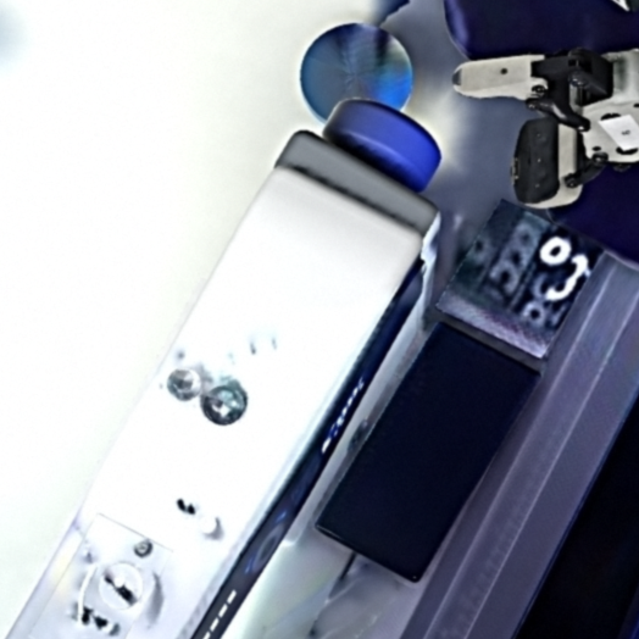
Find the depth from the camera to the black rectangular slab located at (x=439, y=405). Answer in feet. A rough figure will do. 6
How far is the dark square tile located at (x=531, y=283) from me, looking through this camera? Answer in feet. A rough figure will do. 6
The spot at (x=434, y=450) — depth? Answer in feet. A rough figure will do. 6
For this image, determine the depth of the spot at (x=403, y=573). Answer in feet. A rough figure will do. 6
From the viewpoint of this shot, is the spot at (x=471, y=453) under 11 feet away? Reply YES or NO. YES.
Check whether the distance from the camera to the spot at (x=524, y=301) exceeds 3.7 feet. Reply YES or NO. YES.
